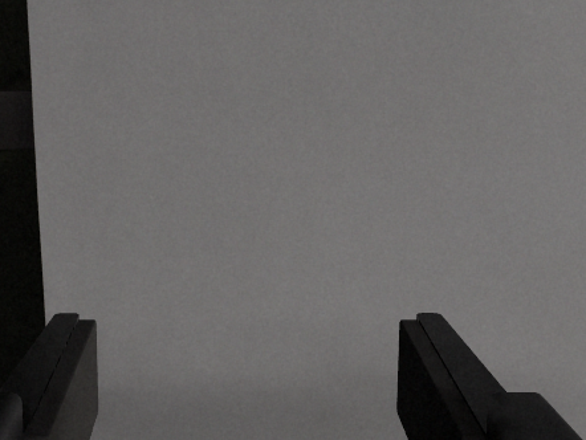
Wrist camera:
Q: Please tell me the depth of pixel <452, 237> as seen from the camera. Answer in a sentence.
A: Pixel <452, 237> lies at roughly 0.344m from the camera.
Q: If the gripper moves 0.2m in the direction it points, is it still short of pixel <216, 248>, or not? (Y/N)
A: N
Q: Do I correct left or right to get aligned with pixel <452, 237>? Answer in a sentence.
A: Aligning the TCP with pixel <452, 237> requires a shift to the right.
